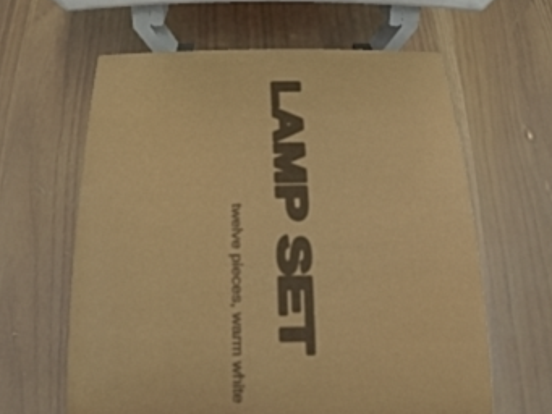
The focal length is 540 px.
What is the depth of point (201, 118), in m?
0.207
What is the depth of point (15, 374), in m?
0.263
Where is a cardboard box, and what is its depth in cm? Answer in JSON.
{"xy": [227, 312], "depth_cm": 18.0}
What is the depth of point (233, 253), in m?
0.187
